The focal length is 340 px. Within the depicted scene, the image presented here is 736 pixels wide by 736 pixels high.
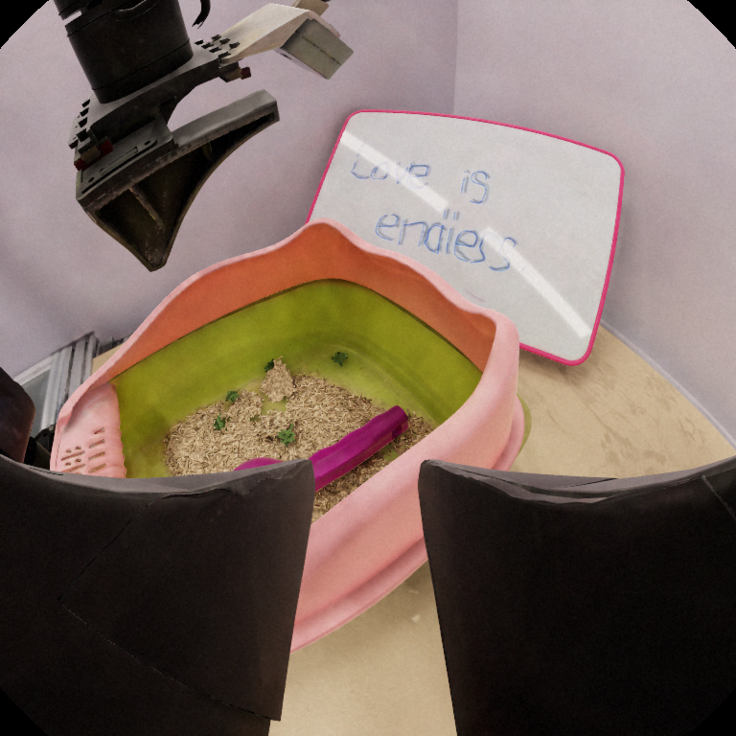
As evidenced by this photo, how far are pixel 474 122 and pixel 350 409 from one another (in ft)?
1.378

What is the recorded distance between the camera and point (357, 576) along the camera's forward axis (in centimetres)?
14.2

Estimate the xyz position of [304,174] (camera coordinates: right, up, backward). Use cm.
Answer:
(-10.4, 31.5, -47.9)

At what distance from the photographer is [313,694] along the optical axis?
0.516 feet

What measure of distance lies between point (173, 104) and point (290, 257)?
0.180m

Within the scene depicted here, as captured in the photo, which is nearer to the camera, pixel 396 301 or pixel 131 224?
pixel 131 224

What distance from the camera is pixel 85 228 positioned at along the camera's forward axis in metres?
0.329

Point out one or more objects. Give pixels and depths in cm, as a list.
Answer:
- purple scoop (324, 463): 25.1 cm

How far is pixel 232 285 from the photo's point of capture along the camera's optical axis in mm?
289

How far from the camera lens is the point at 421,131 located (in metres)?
0.393

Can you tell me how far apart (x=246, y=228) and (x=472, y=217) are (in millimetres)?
346

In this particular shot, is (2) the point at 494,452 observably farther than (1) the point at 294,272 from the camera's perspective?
No

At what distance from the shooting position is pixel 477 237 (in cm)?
37.5

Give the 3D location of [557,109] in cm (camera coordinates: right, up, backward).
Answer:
(29.9, 40.8, -35.9)

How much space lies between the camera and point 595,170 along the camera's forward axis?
310mm

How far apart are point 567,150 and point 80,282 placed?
71.9 cm

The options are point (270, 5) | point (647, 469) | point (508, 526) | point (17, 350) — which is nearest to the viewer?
point (508, 526)

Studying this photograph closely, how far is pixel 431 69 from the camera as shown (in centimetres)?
44.1
